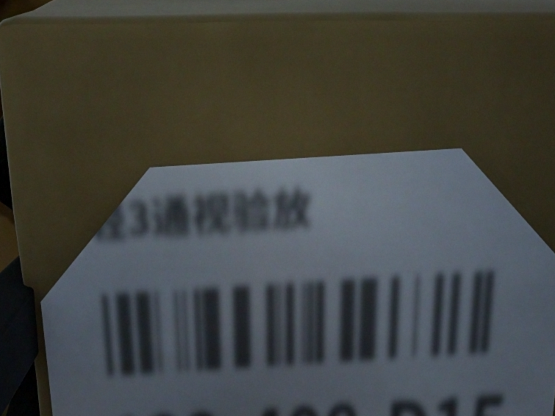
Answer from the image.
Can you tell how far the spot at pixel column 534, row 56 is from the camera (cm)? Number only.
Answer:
10
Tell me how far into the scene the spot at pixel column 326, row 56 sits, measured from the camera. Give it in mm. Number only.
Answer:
95
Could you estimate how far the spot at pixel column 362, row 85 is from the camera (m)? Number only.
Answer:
0.10
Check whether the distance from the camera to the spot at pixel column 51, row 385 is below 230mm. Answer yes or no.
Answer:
Yes.
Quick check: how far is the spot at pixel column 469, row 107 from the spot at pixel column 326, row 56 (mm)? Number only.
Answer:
18
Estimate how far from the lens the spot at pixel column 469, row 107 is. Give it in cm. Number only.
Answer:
10
